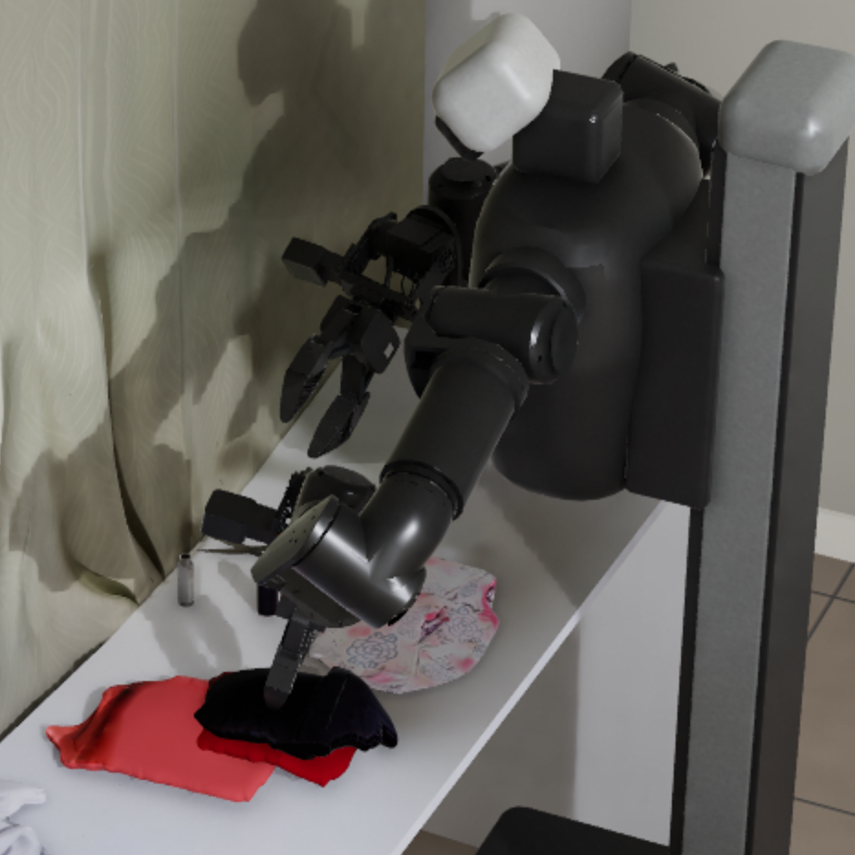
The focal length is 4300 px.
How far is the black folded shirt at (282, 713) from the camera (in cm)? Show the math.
Physical size ≈ 20.3 cm
Edges: (194, 713), (388, 713)
Size in the image = 388 - 194 = 194 px
Distance from the camera = focal length × physical size / size in the image = 4300 × 20.3 / 194 = 449.9 cm
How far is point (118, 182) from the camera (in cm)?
450.5
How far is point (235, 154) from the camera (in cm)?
473.7
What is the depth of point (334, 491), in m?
4.203
